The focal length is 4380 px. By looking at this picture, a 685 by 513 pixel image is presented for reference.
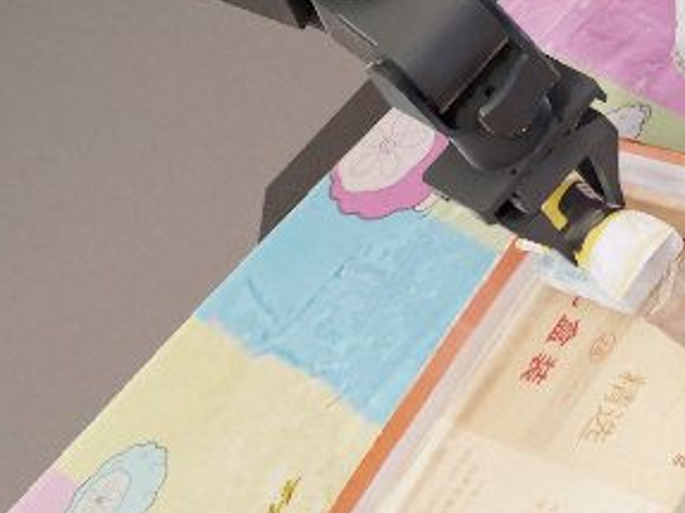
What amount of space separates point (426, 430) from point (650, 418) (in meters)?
0.16

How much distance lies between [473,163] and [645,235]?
4.40 inches

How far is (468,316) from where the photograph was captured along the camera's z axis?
2.59 meters

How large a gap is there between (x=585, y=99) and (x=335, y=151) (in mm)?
1197

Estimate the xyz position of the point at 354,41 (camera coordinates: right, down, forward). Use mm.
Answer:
(7, -119, 2437)

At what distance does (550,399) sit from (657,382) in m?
0.07

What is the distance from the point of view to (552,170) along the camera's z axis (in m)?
2.47

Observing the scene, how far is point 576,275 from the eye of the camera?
2563 mm

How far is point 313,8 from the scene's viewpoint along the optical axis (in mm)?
2485

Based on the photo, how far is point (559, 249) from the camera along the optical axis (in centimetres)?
250.9

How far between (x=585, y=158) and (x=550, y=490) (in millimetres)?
195

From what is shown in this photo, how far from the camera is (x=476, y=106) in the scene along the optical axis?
2431 millimetres

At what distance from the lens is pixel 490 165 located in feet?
8.09

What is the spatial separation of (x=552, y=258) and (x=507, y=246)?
0.102 feet

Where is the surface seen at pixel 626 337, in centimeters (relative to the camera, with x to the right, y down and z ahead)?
(16.5, 4.7, 254.6)

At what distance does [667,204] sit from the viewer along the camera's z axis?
2.60 meters

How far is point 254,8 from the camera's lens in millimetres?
2480

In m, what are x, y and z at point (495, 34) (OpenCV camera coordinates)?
(0.084, -0.123, 2.418)
